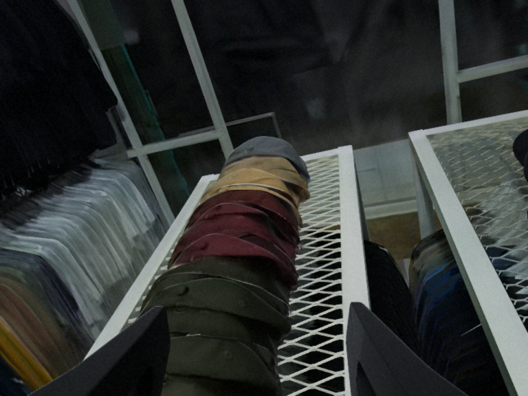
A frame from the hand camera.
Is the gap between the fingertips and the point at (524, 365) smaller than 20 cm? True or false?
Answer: false
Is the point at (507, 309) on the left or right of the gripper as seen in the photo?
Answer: right
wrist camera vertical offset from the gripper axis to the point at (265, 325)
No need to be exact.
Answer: 25 cm down
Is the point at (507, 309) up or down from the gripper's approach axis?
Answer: down
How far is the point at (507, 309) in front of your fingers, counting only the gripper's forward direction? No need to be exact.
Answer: 27 cm
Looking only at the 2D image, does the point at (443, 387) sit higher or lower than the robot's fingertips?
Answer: lower
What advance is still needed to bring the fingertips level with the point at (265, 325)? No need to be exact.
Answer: 26 cm
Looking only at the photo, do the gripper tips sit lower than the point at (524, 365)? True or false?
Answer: false
